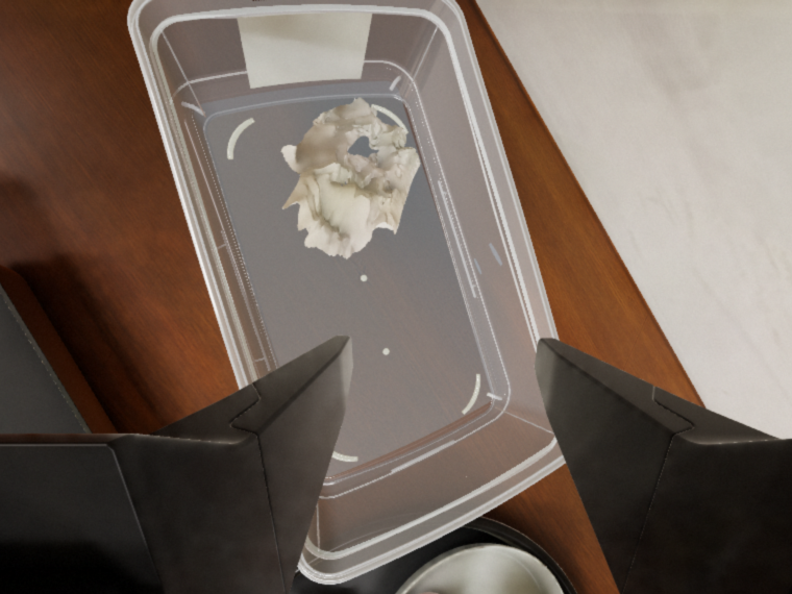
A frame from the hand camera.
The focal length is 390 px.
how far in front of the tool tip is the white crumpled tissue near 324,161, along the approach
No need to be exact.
0.20 m
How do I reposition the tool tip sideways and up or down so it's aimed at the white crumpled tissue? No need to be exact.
0.07 m left, then 0.04 m up
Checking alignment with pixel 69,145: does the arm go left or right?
Left
